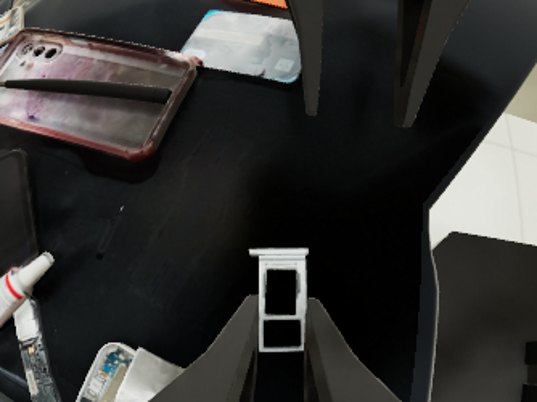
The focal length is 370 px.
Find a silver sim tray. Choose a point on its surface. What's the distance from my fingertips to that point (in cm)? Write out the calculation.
Where the fingertips would meet: pixel (282, 311), depth ≈ 11.0 cm
Silver sim tray: pixel (290, 256), depth ≈ 11.8 cm
Ahead = object depth − fingertip depth = 11.8 − 11.0 = 0.8 cm
Right of the fingertips ≈ 0.3 cm
Down from the fingertips ≈ -1.7 cm
Straight-line distance = √(ahead² + right² + down²) = √(0.8² + 0.3² + (-1.7)²) = 1.9 cm
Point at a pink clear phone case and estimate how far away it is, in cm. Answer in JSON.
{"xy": [87, 127], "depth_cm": 20.2}
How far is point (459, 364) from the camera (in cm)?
67.0
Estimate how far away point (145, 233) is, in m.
0.194
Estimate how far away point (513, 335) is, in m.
0.682
